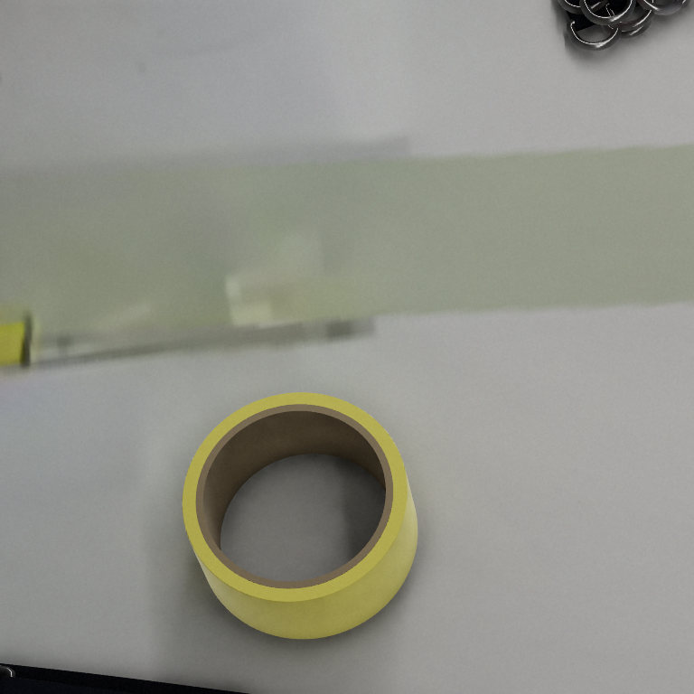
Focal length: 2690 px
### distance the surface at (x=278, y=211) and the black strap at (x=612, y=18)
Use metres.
0.2 m

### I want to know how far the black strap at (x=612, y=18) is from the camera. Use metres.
1.2 m

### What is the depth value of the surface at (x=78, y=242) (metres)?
1.2 m

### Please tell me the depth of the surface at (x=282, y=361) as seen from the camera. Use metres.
1.2 m

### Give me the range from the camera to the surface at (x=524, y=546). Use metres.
1.1 m

